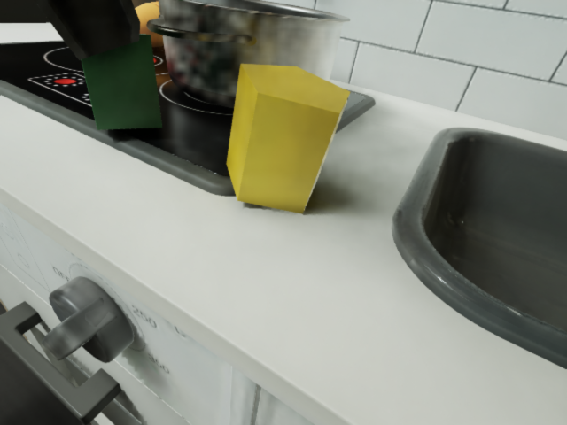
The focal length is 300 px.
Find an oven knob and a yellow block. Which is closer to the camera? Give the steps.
Oven knob: pixel (87, 327), depth ≈ 12.2 cm
Yellow block: pixel (263, 163), depth ≈ 10.0 cm
Compare the depths: 10.0 < 12.2
Closer: yellow block
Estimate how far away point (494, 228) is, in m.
0.216
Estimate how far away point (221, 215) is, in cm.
10.8
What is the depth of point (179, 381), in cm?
13.9
